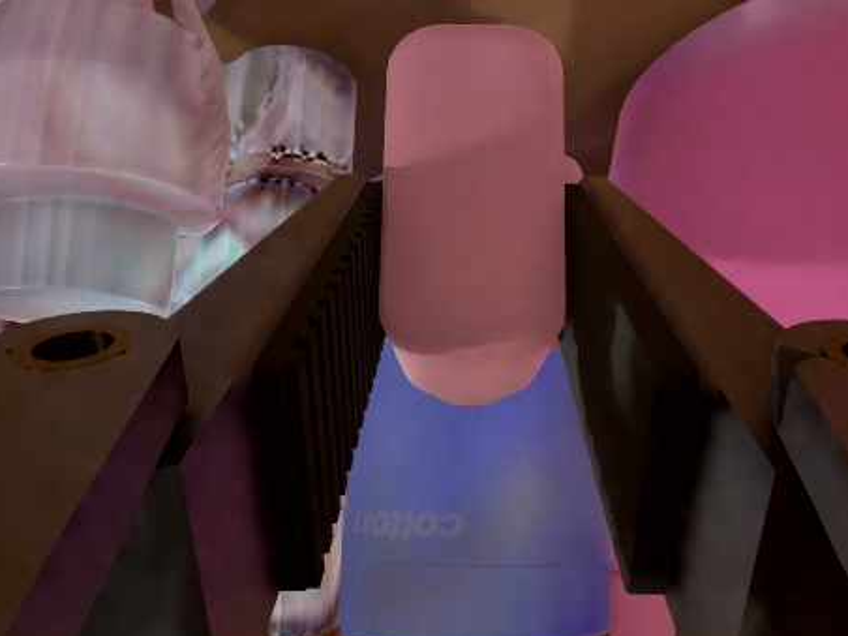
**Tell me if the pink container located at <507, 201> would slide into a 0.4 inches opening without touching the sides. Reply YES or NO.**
NO.

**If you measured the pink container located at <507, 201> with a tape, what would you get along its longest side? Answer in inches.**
2.4 inches.

